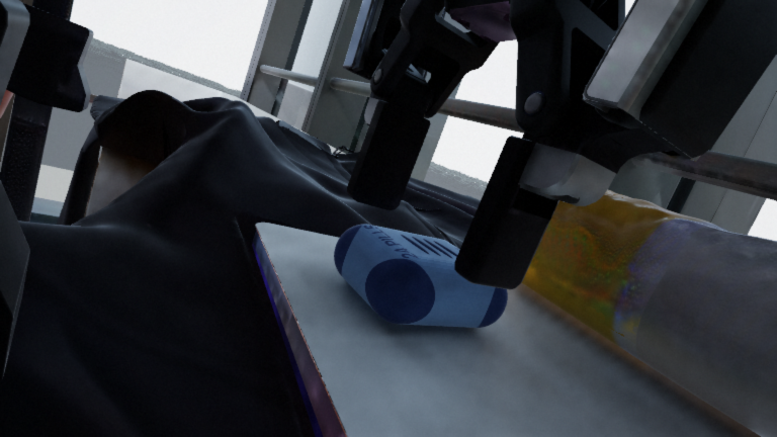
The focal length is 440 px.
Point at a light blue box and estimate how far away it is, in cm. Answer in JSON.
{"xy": [382, 268], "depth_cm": 12.3}
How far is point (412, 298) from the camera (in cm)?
11.9
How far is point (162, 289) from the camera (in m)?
0.112
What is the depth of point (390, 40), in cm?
18.2
